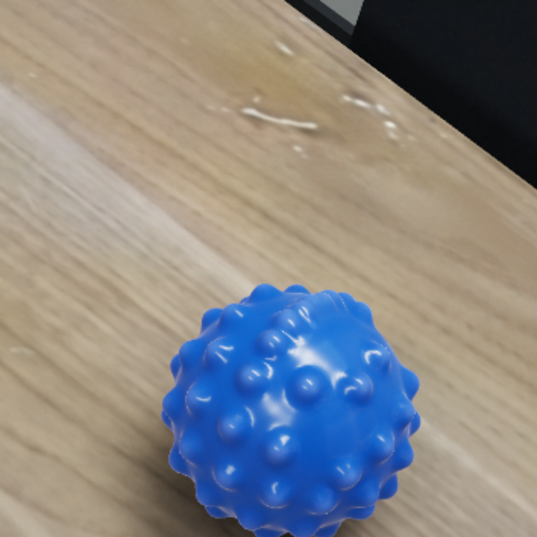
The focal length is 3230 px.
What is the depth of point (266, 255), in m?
0.86
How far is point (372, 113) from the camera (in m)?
0.91
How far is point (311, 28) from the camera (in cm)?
92.9
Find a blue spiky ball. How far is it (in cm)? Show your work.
Location: (295, 387)
Endpoints: (215, 308), (363, 520)
Size in pixels = √((363 − 215)² + (520 − 308)²) = 259 px
Physical size ≈ 6.1 cm
Depth = focal length × physical size / size in pixels = 3230 × 6.1 / 259 = 76.1 cm
